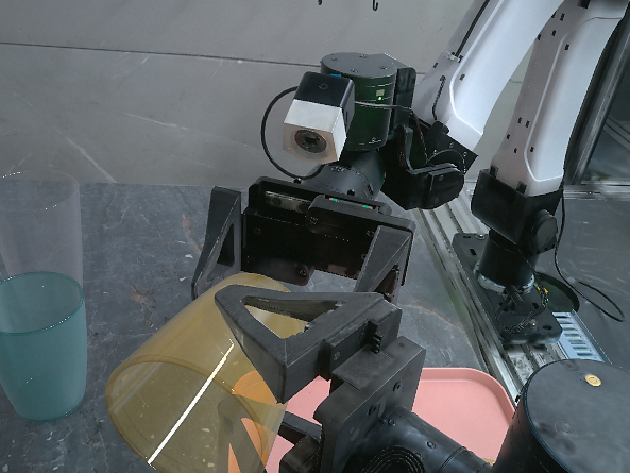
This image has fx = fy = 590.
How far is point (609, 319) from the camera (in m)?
0.72
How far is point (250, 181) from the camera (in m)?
0.98
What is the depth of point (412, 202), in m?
0.50
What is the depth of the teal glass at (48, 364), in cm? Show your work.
Physical size ~ 13.0 cm
Opposite edges: (18, 274), (66, 416)
Size in the image = sqrt((66 - 18)**2 + (416 - 274)**2) = 150 px
Depth = focal length * physical size / size in the image = 590 * 13.0 / 150 = 51.1 cm
